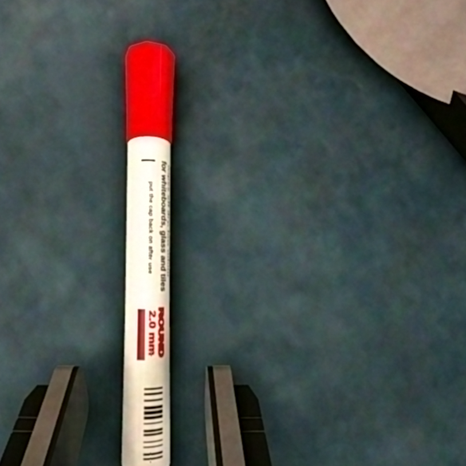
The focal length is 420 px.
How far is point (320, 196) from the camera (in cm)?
15.2
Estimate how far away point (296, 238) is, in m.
0.151
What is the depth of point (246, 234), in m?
0.151
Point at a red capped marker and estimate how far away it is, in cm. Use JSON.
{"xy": [142, 395], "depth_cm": 13.0}
